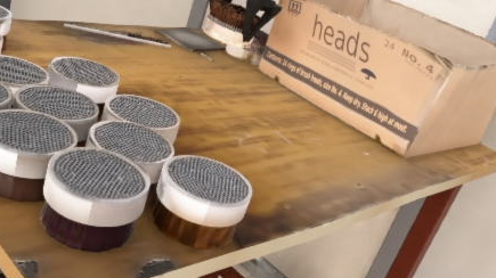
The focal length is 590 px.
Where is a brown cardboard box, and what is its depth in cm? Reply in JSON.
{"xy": [429, 67], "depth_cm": 85.0}
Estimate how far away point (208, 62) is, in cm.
105.3
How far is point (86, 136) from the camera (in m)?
0.591
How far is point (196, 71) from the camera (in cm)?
98.6
